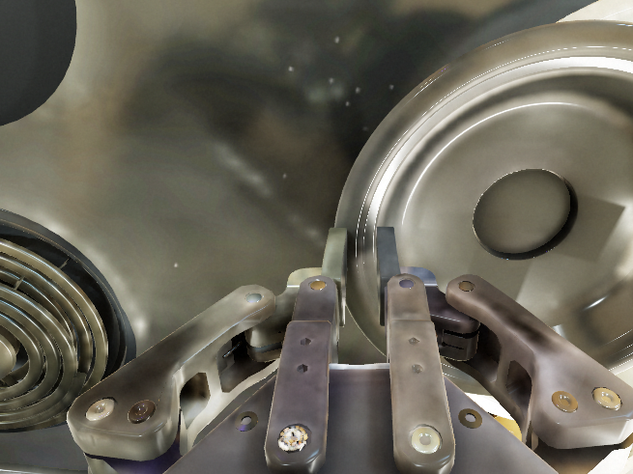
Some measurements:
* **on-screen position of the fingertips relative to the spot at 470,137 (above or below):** below
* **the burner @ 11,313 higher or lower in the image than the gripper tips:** lower
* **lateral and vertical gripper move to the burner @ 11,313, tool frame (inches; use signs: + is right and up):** [-9.5, -4.1]
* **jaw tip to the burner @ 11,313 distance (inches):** 10.9
